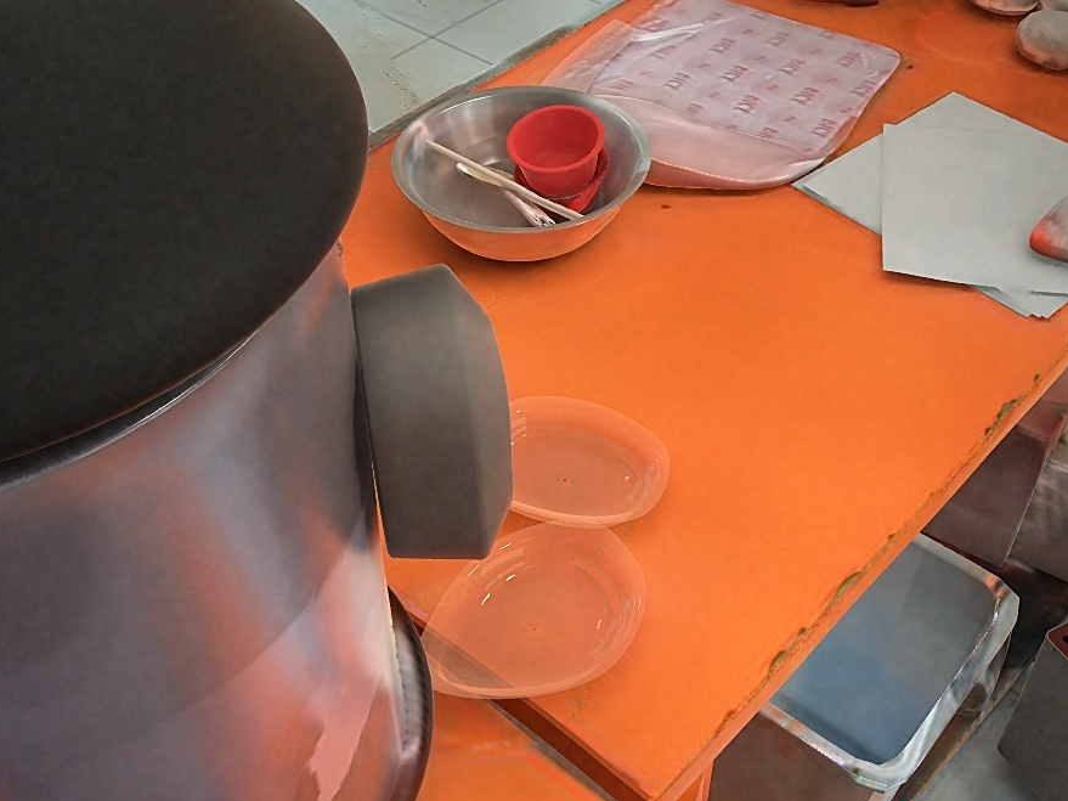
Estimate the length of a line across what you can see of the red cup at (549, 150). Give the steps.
Physical size ~ 8.7 cm
Edges: (506, 150), (600, 150)
Apparent size = 600 - 506 = 94 px
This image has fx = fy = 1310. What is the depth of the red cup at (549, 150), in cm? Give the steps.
Depth = focal length * physical size / apparent size = 1310 * 8.7 / 94 = 121.2 cm
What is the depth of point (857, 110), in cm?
136.2
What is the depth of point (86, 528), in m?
0.469
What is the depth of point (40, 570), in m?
0.470
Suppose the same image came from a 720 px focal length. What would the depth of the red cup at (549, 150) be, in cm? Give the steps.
Depth = focal length * physical size / apparent size = 720 * 8.7 / 94 = 66.6 cm
